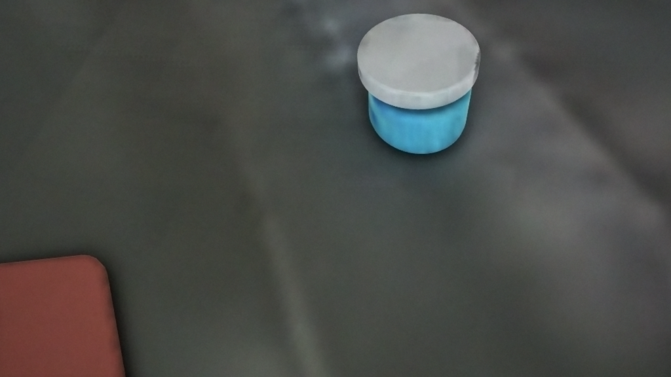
> i need the depth for pixel (453,44)
around 36.9cm
> Would pixel (267,50) be farther from the viewpoint than the jar seen at (399,63)?
yep
> Of the two, pixel (217,64) and pixel (40,376), which is closest to the camera?
pixel (40,376)
> Estimate how far from the lens pixel (536,256) is.
around 34.7cm
> Guess how far pixel (641,173) is from the lens.
around 36.7cm
> Is the gap between the camera and pixel (299,208) smaller than 92cm?
yep
